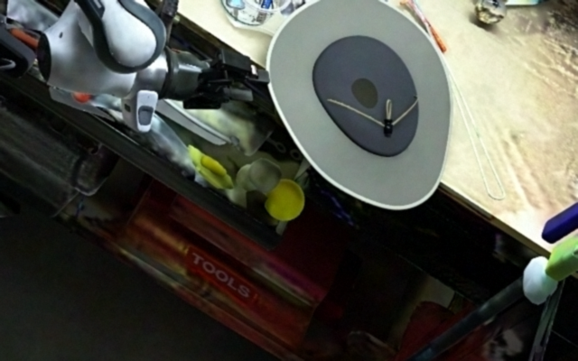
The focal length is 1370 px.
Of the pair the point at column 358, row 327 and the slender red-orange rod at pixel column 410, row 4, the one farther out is the point at column 358, row 327.
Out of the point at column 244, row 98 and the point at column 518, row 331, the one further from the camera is the point at column 518, row 331.
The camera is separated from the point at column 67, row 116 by 2.3 m.
